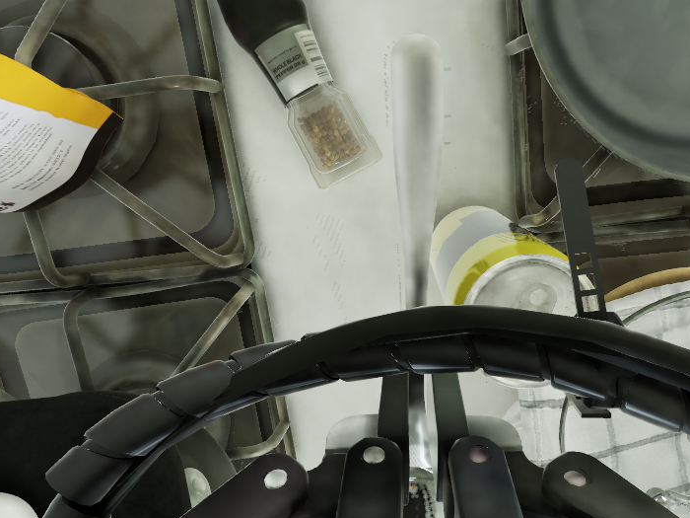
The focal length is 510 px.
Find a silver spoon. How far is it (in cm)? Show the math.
Location: (412, 150)
Endpoints: (395, 171), (440, 171)
Size in pixels = 440 − 395 = 45 px
Real size ≈ 1.2 cm
Depth = focal length × real size / size in pixels = 510 × 1.2 / 45 = 13.6 cm
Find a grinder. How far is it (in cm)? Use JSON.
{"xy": [339, 126], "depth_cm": 27.6}
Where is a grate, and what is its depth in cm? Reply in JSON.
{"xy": [541, 221], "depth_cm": 29.8}
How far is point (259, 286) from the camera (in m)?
0.331
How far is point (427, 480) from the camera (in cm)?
16.8
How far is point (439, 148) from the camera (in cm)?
12.9
